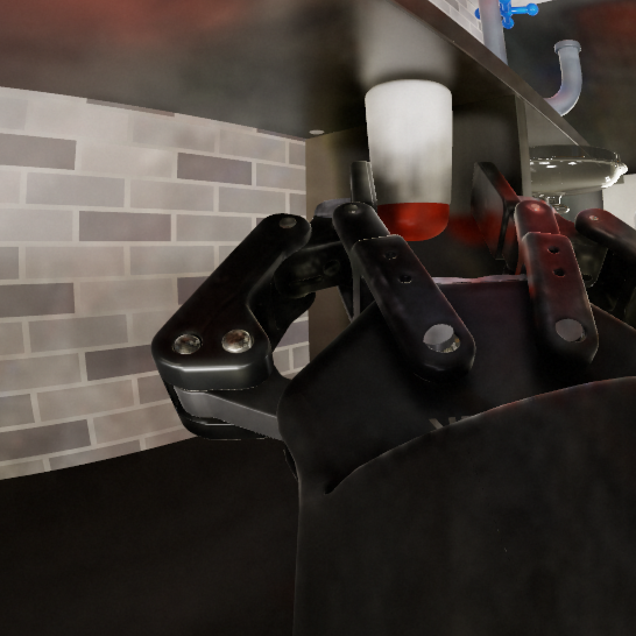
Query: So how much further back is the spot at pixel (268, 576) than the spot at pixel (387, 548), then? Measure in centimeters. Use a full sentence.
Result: The spot at pixel (268, 576) is more remote from the camera than the spot at pixel (387, 548) by 7.2 centimeters.
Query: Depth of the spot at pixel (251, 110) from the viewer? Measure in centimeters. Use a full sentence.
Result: The distance from the camera to the spot at pixel (251, 110) is 18.1 centimeters.
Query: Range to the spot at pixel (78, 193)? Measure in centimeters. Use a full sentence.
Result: The camera is separated from the spot at pixel (78, 193) by 15.7 centimeters.
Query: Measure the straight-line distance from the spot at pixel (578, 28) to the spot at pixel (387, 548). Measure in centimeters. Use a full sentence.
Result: The estimated distance from the spot at pixel (387, 548) to the spot at pixel (578, 28) is 50.9 centimeters.
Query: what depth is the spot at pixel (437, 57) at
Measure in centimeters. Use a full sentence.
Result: The estimated depth of the spot at pixel (437, 57) from the camera is 12.3 centimeters.
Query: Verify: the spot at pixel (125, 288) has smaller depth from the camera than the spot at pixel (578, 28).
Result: Yes
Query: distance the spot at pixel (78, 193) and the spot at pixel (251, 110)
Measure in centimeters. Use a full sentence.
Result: The Euclidean distance from the spot at pixel (78, 193) to the spot at pixel (251, 110) measures 8.3 centimeters.
